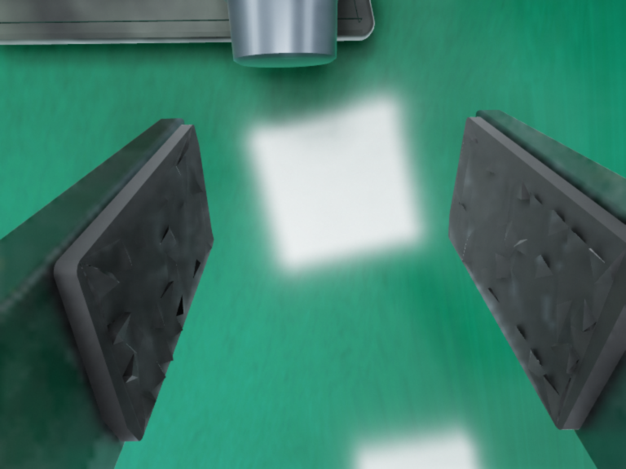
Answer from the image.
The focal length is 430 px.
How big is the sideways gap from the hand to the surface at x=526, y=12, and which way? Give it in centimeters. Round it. right: 7 centimeters
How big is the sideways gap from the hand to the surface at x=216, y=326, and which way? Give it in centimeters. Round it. left: 4 centimeters
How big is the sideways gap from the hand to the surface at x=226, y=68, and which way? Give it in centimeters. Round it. left: 3 centimeters
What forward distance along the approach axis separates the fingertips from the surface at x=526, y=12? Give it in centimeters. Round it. 8 centimeters
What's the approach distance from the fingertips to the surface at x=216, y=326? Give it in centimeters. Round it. 6 centimeters
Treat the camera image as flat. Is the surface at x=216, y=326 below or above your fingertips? below
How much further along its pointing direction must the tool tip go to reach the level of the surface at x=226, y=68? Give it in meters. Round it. 0.08 meters
